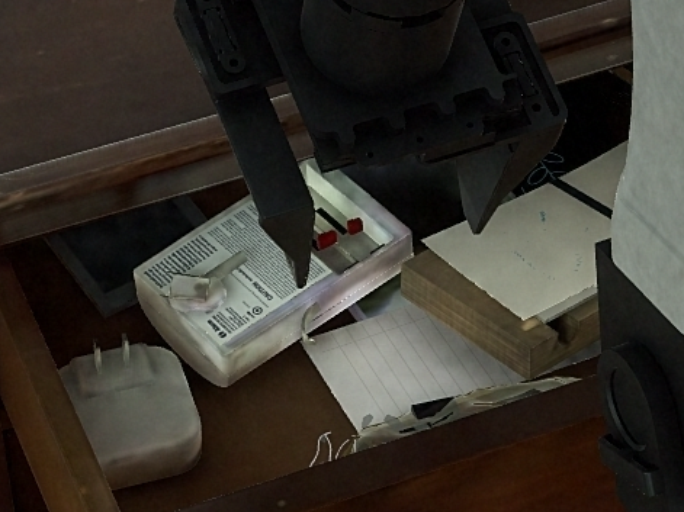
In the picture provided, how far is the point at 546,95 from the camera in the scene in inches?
39.80

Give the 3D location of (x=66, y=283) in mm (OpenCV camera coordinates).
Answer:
(-127, 13, 1222)

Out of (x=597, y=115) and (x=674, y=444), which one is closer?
(x=674, y=444)

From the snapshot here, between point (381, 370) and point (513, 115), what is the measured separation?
20.7cm

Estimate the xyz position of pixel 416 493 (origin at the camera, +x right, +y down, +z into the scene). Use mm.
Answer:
(30, 95, 1066)

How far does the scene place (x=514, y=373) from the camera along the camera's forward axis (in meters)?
1.168

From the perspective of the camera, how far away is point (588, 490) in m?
1.116

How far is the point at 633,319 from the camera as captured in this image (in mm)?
746

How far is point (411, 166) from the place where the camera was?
1265 mm

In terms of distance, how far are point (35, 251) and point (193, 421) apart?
14.4cm

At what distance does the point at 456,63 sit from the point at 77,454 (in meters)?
0.223

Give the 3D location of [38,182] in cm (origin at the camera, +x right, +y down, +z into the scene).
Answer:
(-12.3, -3.0, 107.6)

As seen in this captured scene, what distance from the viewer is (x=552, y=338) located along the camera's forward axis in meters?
1.134

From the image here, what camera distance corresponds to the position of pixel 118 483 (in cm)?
113.8

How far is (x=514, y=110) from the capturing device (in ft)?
3.268

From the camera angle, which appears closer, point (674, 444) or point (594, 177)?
point (674, 444)

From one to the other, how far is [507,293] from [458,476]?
112 mm

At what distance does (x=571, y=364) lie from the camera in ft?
3.840

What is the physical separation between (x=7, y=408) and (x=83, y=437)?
120mm

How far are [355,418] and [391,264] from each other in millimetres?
79
